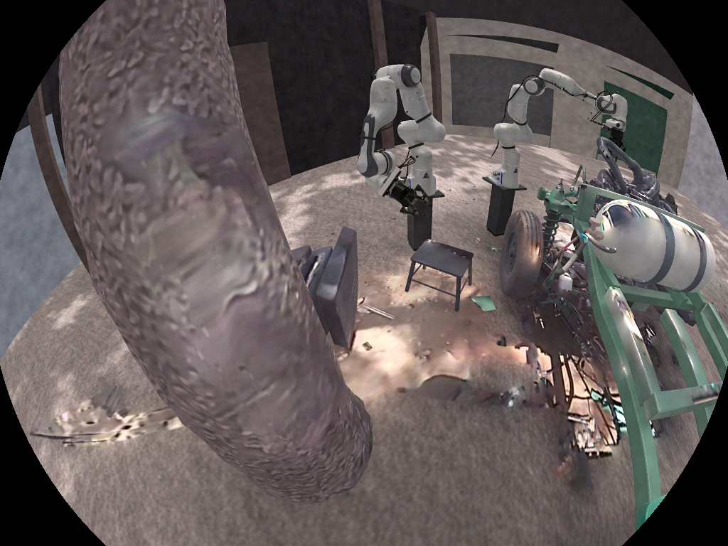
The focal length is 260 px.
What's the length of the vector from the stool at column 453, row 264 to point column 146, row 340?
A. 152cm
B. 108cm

B. 108cm

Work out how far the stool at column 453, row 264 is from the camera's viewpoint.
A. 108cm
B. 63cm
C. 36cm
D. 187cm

A. 108cm

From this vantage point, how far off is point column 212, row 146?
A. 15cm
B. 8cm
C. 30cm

C. 30cm

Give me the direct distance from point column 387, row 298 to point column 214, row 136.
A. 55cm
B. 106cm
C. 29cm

B. 106cm

